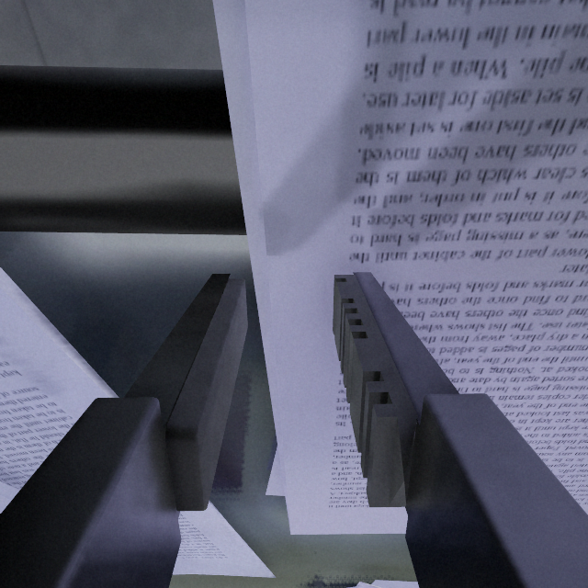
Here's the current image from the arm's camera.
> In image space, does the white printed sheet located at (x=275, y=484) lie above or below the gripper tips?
below
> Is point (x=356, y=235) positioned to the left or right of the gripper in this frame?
right
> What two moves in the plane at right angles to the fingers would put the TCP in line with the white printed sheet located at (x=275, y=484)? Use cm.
0.8 left, 11.6 down
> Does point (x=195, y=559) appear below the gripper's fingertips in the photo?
yes
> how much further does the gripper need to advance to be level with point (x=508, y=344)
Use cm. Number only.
2.6
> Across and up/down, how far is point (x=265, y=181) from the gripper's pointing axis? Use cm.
0.5 left, 2.2 up
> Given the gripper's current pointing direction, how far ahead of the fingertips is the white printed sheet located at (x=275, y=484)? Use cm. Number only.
6.2
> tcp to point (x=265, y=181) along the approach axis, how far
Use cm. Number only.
0.9
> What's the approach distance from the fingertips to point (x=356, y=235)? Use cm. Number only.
1.4
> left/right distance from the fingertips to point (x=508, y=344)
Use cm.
6.1 right
